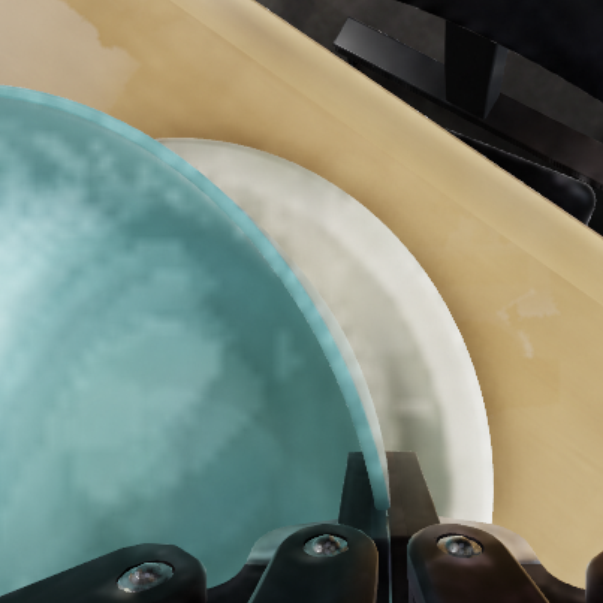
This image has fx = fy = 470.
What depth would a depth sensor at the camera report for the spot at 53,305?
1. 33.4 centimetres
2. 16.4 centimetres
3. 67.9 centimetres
2.
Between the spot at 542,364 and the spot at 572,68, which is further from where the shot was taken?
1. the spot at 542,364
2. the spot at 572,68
2.
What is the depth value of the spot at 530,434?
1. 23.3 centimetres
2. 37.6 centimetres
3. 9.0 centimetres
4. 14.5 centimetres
4.
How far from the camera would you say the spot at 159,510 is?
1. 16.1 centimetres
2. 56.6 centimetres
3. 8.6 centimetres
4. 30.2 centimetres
1.
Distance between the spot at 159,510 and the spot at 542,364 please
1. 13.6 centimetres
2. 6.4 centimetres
1.
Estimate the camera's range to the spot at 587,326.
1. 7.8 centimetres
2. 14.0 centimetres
2.
